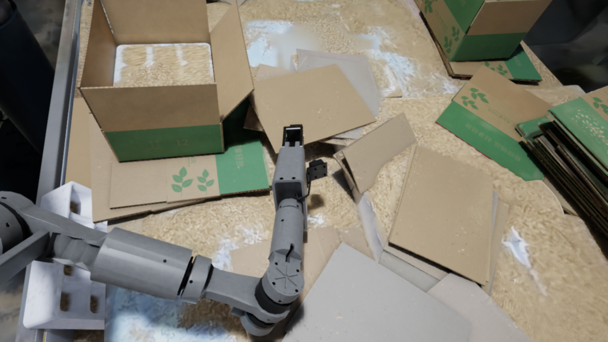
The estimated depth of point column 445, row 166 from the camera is 67.0 cm.
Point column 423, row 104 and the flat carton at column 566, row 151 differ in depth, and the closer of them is the flat carton at column 566, row 151.
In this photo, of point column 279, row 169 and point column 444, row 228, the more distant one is point column 444, row 228.
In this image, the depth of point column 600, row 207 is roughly 60.8 cm.
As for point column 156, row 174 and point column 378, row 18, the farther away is point column 378, row 18.
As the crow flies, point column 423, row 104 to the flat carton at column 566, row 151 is 28.9 cm.
